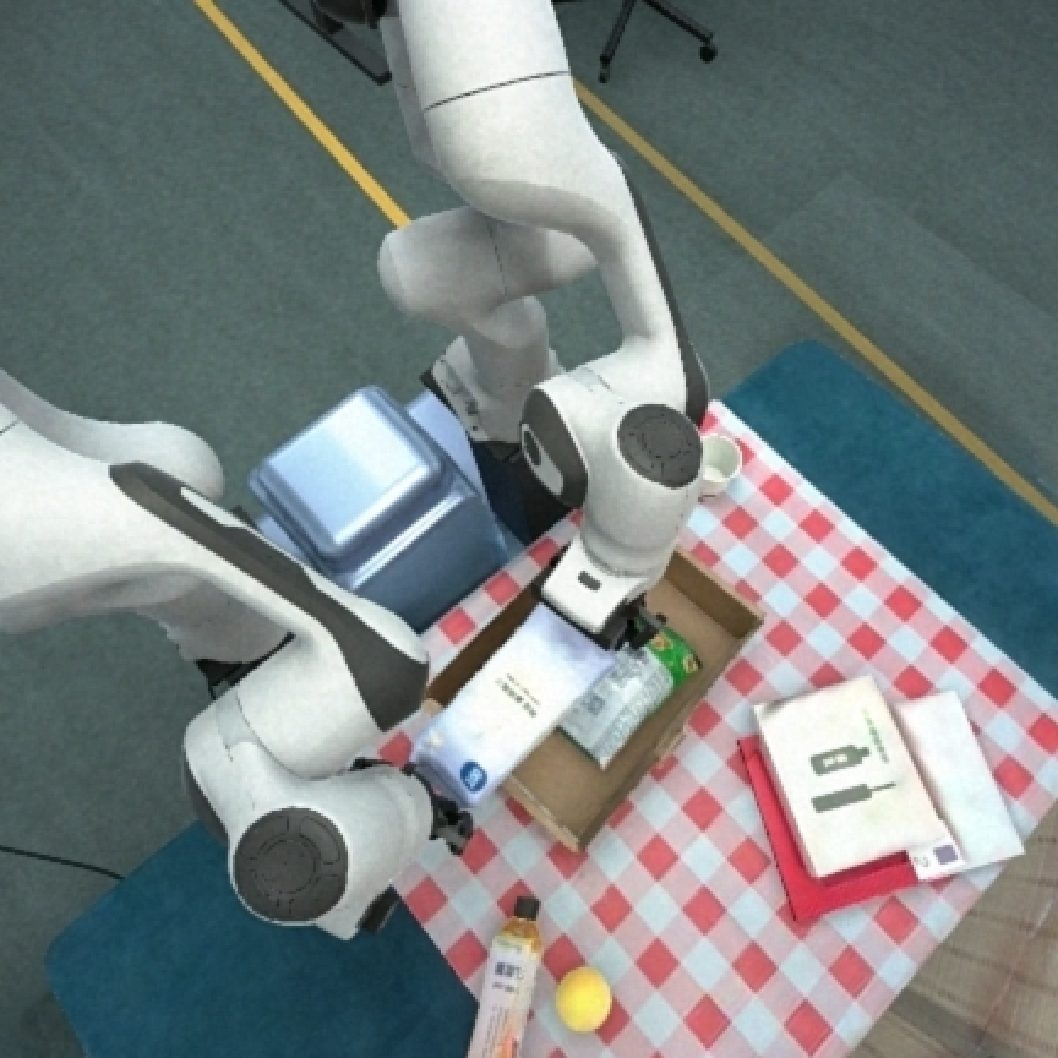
Q: Is the white product box @ (851, 804)'s width under 0.1 m? Return a boolean.
A: false
Q: Tell me the distance from the viewpoint to the cardboard box @ (552, 767).
A: Looking through the camera, the cardboard box @ (552, 767) is about 0.960 m away.
Q: Please report the distance between the lens and the orange drink bottle @ (503, 968).
A: In camera coordinates, the orange drink bottle @ (503, 968) has a depth of 0.828 m.
Q: Find the distance between the white product box @ (851, 804) and the red flat booklet @ (831, 895).
A: The vector from the white product box @ (851, 804) to the red flat booklet @ (831, 895) has a length of 0.110 m.
